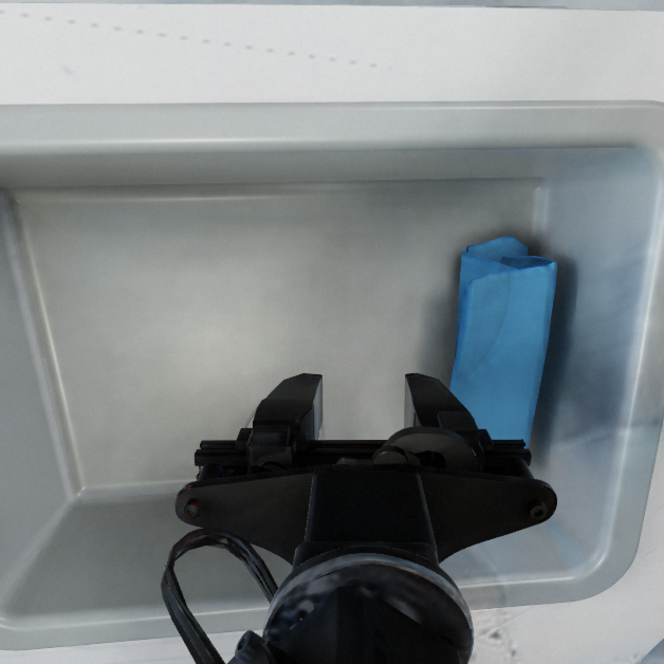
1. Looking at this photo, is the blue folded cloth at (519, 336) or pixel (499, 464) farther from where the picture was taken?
Looks like the blue folded cloth at (519, 336).
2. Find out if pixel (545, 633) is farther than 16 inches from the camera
No
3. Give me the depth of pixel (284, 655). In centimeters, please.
9.3 centimeters.
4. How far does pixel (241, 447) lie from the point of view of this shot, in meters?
I'd estimate 0.167 meters.
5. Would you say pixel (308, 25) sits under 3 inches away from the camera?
No
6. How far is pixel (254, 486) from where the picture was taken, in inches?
Roughly 5.7 inches from the viewpoint.
